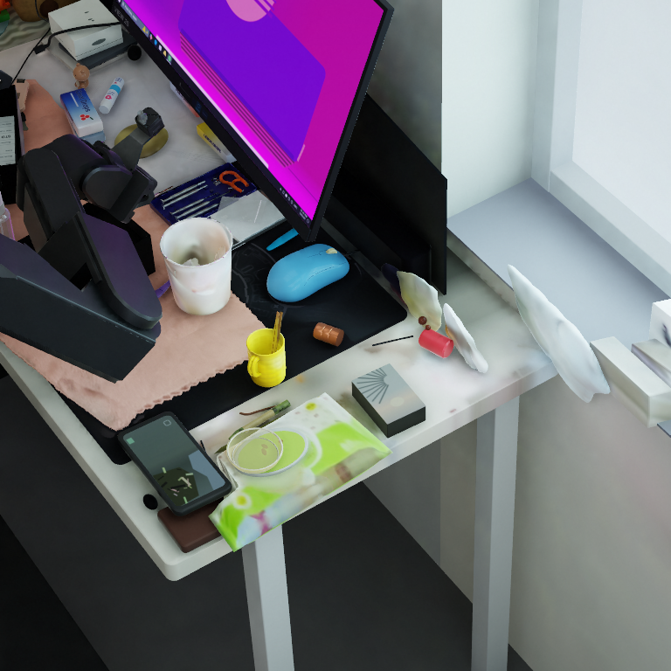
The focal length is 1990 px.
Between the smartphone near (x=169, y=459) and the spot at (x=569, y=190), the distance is 0.66 m.
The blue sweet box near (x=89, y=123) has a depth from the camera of 2.82 m.
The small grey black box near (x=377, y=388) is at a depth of 2.46 m.
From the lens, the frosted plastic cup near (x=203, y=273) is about 2.52 m away.
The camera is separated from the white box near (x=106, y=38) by 2.95 m.
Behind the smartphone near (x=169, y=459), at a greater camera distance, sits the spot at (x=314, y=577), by 0.80 m.
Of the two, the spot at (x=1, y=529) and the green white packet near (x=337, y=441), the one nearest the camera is the green white packet near (x=337, y=441).
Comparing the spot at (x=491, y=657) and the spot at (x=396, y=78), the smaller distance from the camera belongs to the spot at (x=396, y=78).
